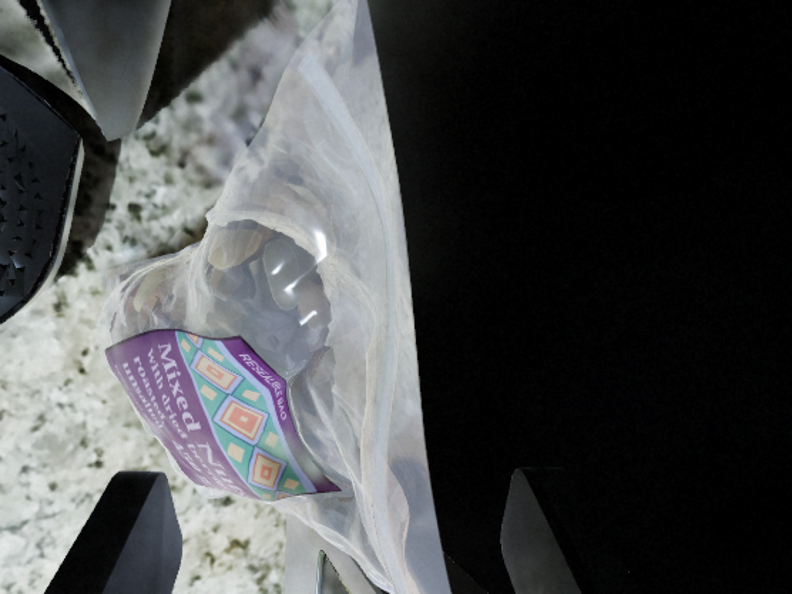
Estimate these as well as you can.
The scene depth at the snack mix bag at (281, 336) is 4.9 inches.
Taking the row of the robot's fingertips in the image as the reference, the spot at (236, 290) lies above it.
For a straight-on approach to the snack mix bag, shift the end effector 0.6 inches to the left and 0.2 inches up.
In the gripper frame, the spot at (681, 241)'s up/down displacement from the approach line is 1.5 inches up.
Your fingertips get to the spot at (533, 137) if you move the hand 1.9 inches to the right, 2.0 inches up and 2.7 inches forward.
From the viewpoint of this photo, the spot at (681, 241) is 3.4 inches away.
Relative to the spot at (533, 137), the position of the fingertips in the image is lower.
